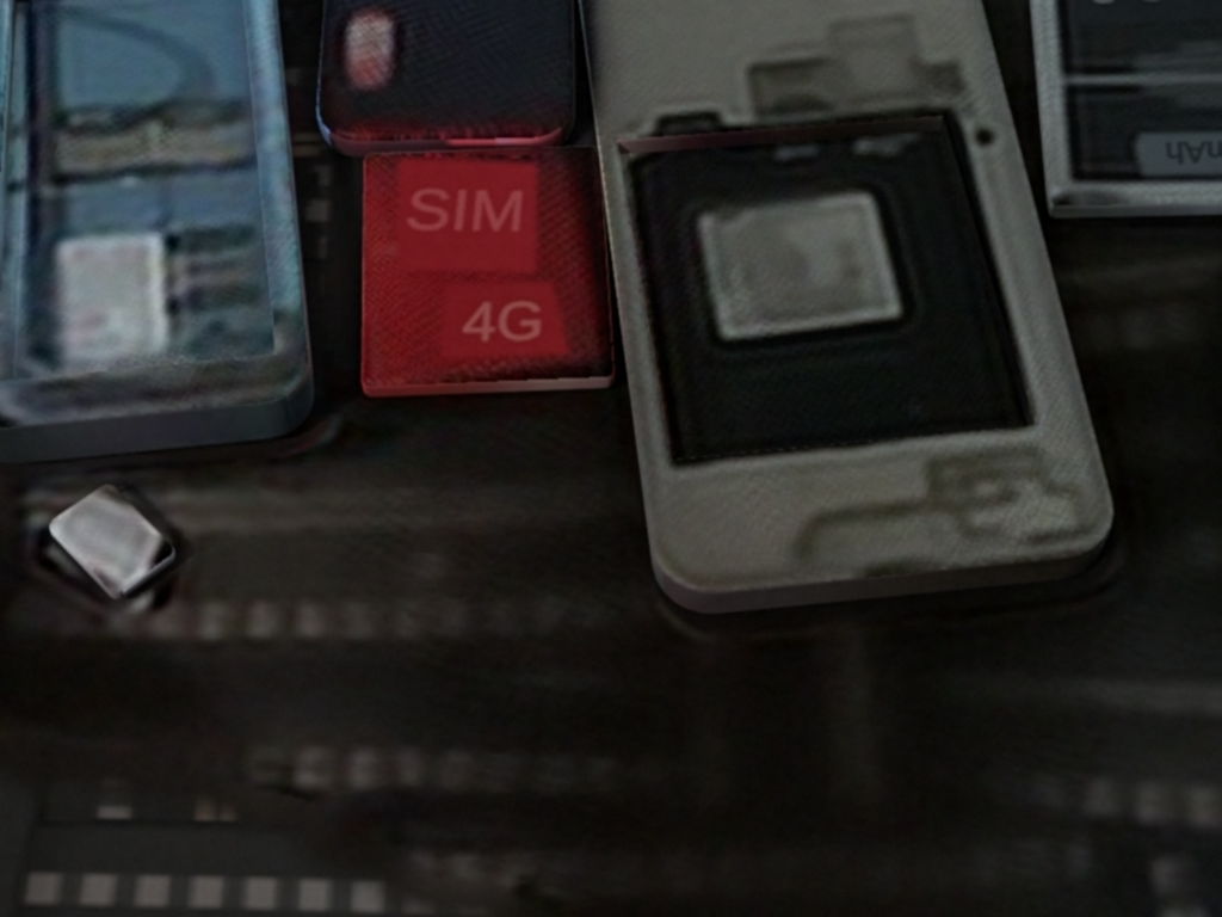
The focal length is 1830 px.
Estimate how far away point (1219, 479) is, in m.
0.286
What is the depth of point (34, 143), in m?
0.309
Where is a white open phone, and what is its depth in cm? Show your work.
Pixel: (750, 151)
Edges: (620, 315), (1048, 260)
Span in the image = √((1048 − 620)² + (315 − 260)²) = 432 px
True span ≈ 7.0 cm
Distance from the camera = focal length × true span ÷ span in the image = 1830 × 7.0 ÷ 432 = 29.7 cm
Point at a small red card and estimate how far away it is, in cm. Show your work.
Pixel: (489, 272)
Edges: (363, 275), (607, 266)
Span in the image = √((607 − 363)² + (275 − 266)²) = 244 px
True span ≈ 4.1 cm
Distance from the camera = focal length × true span ÷ span in the image = 1830 × 4.1 ÷ 244 = 30.7 cm
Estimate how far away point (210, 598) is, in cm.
28.1
